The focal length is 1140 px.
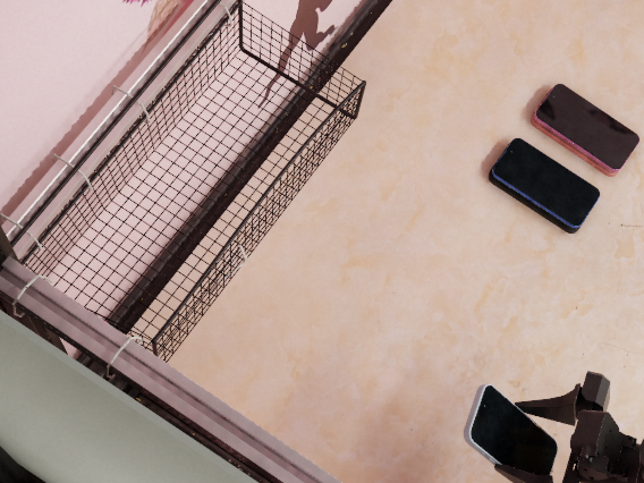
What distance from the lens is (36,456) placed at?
1.164 m

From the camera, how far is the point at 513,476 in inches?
48.28

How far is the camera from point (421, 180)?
160.0 cm

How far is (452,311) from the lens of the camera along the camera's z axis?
153.0 centimetres

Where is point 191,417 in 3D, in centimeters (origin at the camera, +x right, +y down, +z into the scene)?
(-11.4, 15.5, 100.1)

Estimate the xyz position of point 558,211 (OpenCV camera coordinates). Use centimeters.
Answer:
(32.8, -4.2, 156.8)

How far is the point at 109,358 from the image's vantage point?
3.332ft

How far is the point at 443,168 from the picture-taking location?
1.610 m

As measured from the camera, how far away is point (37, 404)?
0.763 metres

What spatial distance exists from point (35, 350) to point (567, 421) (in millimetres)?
835

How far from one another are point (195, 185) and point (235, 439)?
612 mm

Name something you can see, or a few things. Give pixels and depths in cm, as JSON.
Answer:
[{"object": "black phone", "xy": [526, 172], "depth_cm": 158.7}, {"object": "black wire basket", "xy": [332, 113], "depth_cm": 116.5}]

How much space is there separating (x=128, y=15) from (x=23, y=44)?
0.164m

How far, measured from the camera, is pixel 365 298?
1529mm
